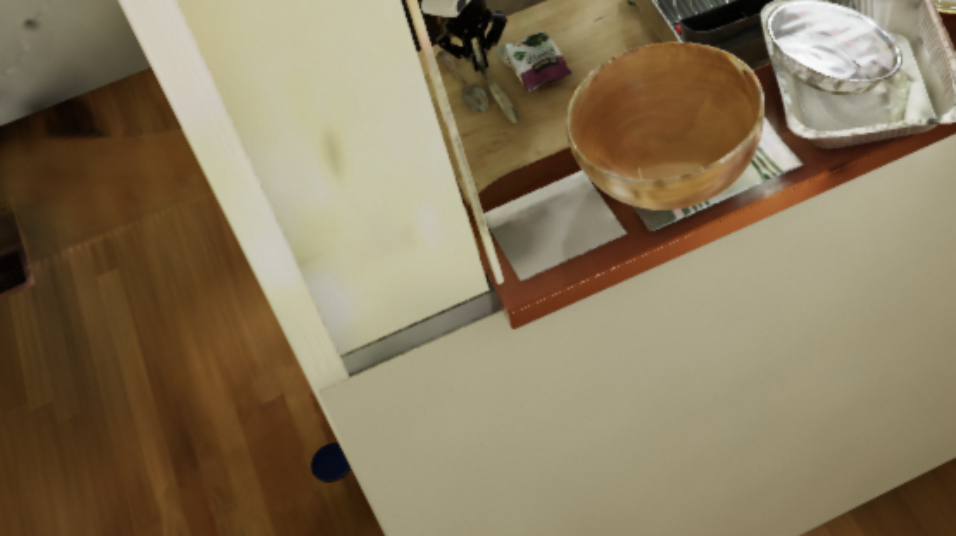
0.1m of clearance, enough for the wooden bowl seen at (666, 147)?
No
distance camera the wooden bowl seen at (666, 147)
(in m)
2.04
